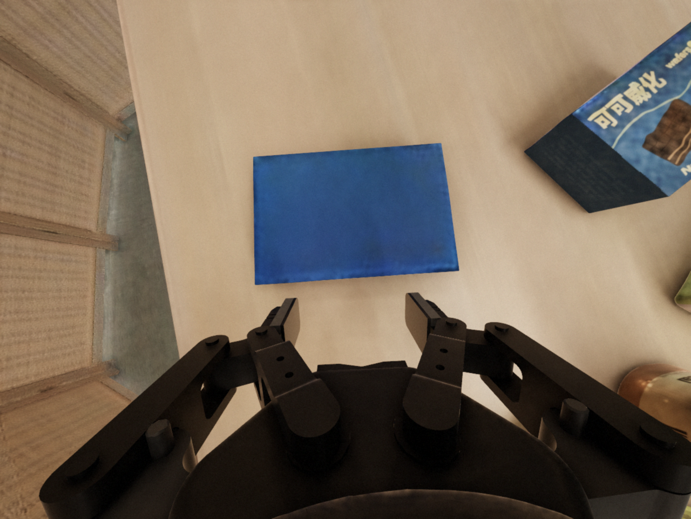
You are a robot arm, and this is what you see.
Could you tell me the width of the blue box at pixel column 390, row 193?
10.4 cm
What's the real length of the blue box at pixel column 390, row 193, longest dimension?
15.6 cm
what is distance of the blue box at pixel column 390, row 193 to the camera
19.0 cm
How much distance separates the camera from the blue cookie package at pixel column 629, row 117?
17.2 cm
